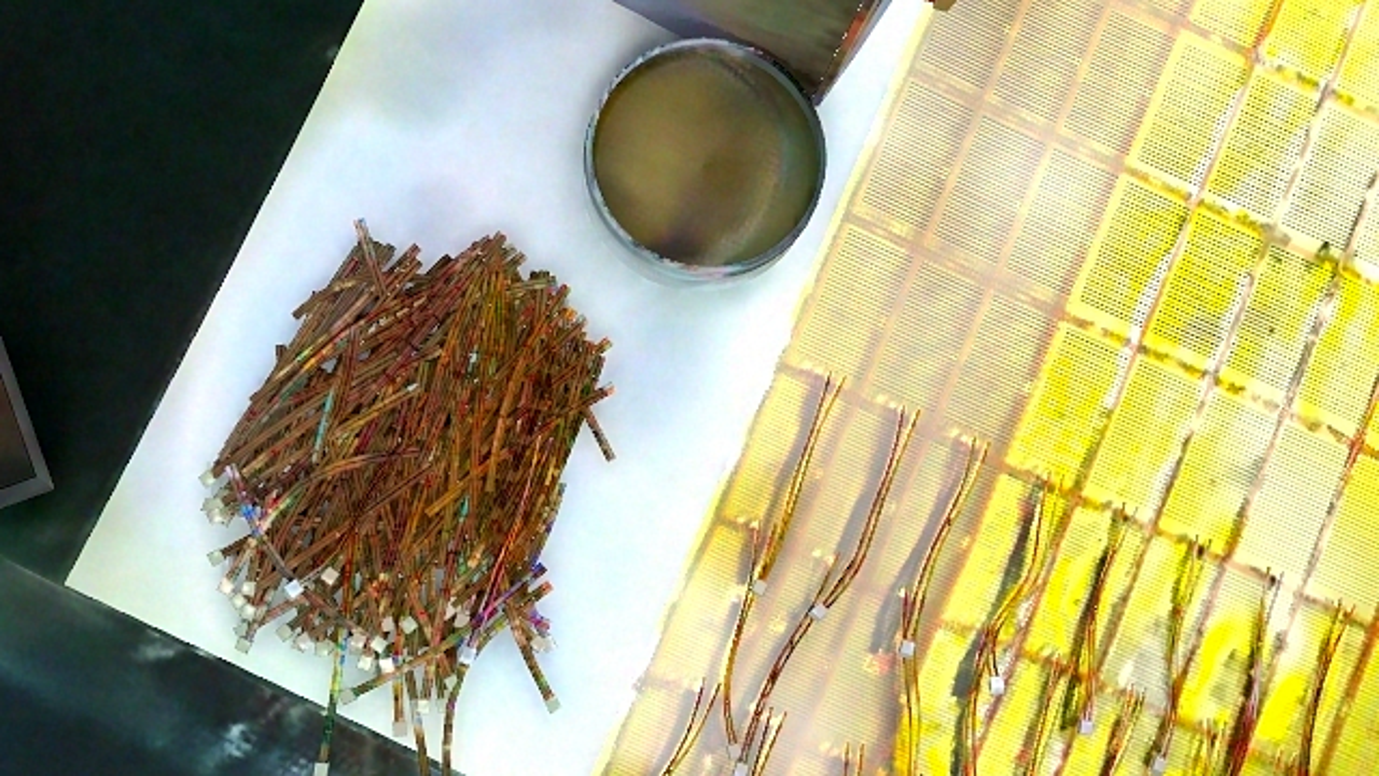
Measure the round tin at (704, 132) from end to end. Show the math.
Actual size: about 7.4 cm
Edges: (704, 38), (704, 291)
Size in the image = 291 - 38 = 253 px
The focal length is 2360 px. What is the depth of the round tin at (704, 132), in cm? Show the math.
Depth = focal length * actual size / size in the image = 2360 * 7.4 / 253 = 69.0 cm
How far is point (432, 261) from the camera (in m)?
0.698
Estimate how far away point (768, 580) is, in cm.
69.2
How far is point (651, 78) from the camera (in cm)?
69.5
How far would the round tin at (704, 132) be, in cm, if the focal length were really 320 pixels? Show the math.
Depth = focal length * actual size / size in the image = 320 * 7.4 / 253 = 9.4 cm
